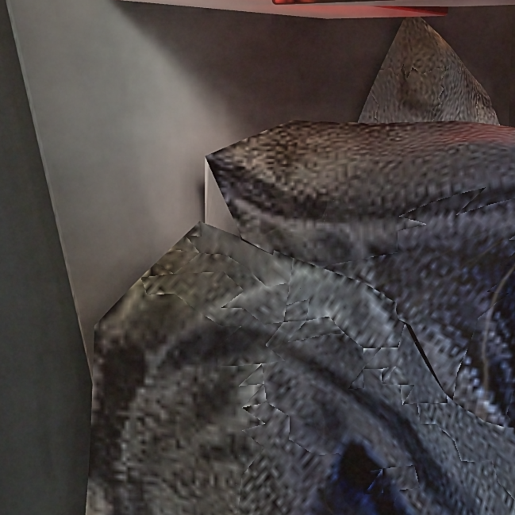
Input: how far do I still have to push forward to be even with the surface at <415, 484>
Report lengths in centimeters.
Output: 2.6 cm.
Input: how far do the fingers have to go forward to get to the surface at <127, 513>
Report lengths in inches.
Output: 1.4 in.
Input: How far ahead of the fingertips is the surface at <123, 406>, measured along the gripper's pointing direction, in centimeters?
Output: 4.5 cm.
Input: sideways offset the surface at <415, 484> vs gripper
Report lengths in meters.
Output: 0.036 m to the right.
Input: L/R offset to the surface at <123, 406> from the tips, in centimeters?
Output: 4.3 cm to the left.
